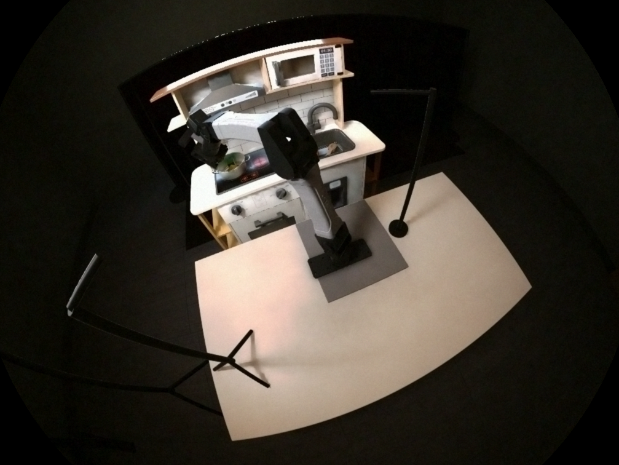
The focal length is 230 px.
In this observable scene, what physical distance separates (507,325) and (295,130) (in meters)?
1.36

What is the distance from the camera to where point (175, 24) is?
3.331 ft

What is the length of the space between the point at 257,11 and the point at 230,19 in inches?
8.92

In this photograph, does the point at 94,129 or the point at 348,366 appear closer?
the point at 348,366

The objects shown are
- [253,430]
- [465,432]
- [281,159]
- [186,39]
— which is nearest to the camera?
[281,159]

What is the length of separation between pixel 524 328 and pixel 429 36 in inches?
82.17

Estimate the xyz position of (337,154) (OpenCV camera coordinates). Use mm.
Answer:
(108, -299, 832)

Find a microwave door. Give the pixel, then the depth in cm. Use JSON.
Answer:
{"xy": [279, 67], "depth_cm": 61.6}

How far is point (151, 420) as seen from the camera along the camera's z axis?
737 millimetres

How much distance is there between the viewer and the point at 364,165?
2.898 ft

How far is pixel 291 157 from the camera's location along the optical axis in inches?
16.61

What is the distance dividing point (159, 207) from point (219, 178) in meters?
1.23

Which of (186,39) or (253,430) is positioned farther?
(186,39)

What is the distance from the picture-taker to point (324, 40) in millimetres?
629

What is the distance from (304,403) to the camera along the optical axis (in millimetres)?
490

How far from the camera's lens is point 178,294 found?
3.870 feet

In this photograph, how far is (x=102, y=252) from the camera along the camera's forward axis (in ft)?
4.82

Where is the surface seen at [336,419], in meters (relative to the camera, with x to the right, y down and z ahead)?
(0.119, 0.809, 0.755)
